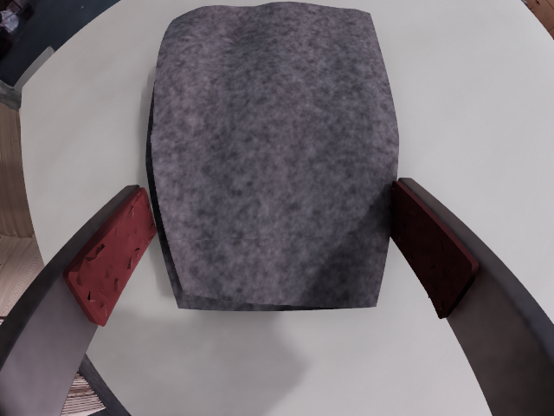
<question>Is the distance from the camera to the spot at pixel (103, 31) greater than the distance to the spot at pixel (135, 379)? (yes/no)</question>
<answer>Yes.</answer>
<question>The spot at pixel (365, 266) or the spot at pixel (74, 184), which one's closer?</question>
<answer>The spot at pixel (365, 266).</answer>
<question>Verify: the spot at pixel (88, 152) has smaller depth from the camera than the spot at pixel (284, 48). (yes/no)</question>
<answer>No.</answer>
